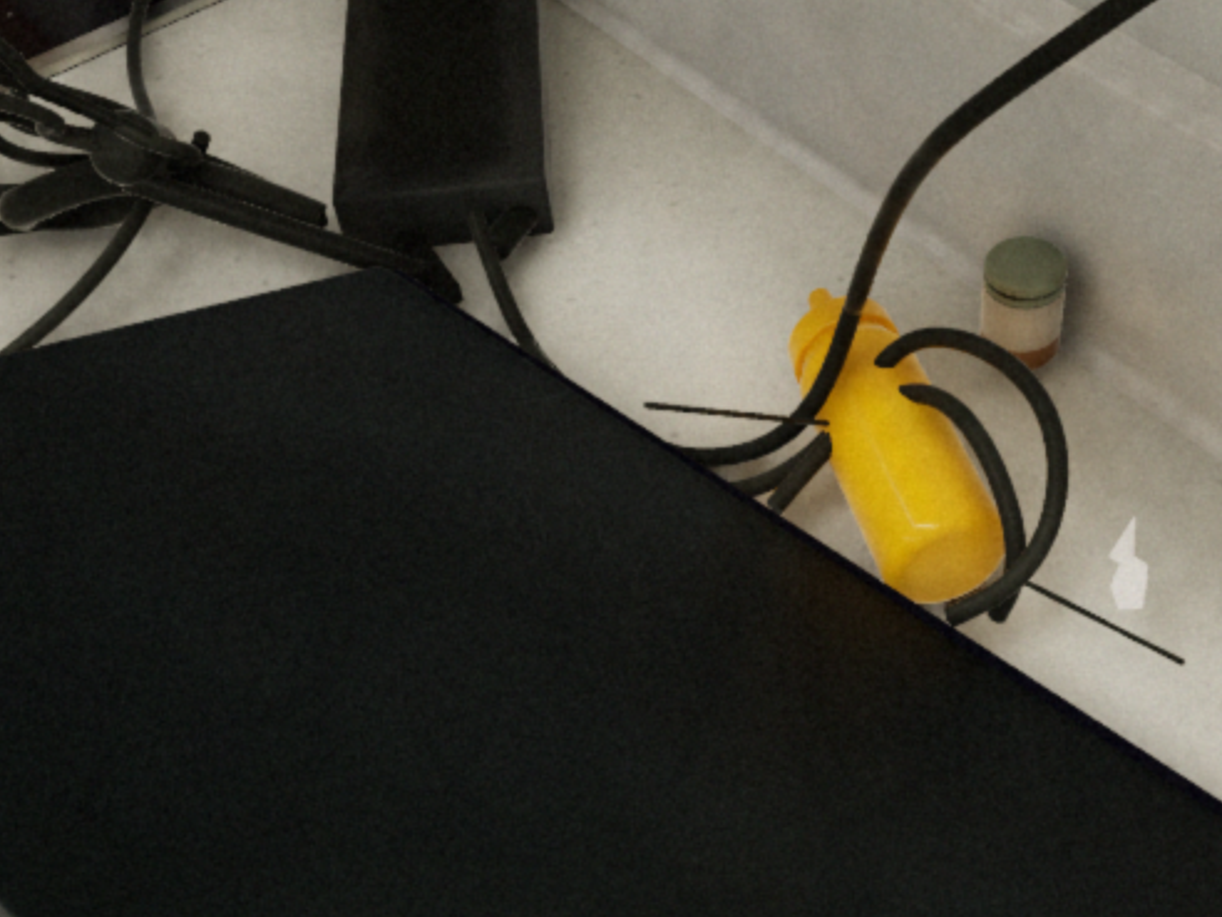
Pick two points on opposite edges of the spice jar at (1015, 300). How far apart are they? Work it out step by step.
Physical size ≈ 2.5 cm
Endpoints: (981, 298), (1062, 305)
Size in the image = √((1062 - 981)² + (305 - 298)²) = 81 px
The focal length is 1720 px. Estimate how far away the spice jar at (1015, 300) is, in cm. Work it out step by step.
Distance = focal length × physical size / size in the image = 1720 × 2.5 / 81 = 53.1 cm
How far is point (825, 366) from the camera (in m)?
0.491
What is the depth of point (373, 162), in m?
0.586
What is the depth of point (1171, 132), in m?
0.469
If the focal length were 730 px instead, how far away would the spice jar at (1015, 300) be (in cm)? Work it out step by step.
Distance = focal length × physical size / size in the image = 730 × 2.5 / 81 = 22.5 cm
